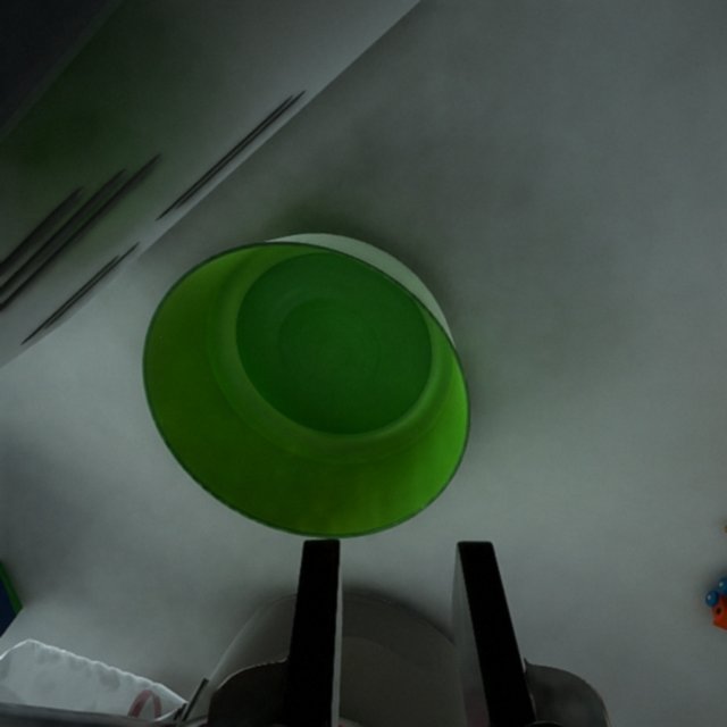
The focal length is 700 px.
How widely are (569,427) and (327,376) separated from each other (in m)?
0.10

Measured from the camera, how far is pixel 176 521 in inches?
13.73

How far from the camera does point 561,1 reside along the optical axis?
212mm

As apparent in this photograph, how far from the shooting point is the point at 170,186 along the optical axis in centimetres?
15.1

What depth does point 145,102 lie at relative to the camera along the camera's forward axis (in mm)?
76

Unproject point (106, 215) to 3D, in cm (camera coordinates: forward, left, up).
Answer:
(12.3, 4.5, 2.6)

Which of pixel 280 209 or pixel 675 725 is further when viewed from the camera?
pixel 675 725

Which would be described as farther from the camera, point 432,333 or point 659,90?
point 432,333

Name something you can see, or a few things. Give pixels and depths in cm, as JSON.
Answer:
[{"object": "green bowl", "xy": [317, 350], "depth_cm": 28.3}]

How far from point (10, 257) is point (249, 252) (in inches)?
6.66

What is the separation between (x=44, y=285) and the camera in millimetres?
145

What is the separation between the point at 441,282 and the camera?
0.26 m

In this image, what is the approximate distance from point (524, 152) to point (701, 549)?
183mm

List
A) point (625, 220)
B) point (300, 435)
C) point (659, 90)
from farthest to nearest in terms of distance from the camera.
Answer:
point (300, 435)
point (625, 220)
point (659, 90)

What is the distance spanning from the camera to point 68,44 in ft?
0.16

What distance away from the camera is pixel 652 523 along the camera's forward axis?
0.957 feet

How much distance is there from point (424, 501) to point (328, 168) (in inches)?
4.96

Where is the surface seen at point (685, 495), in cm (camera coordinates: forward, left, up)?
(28.2, -13.1, -5.4)
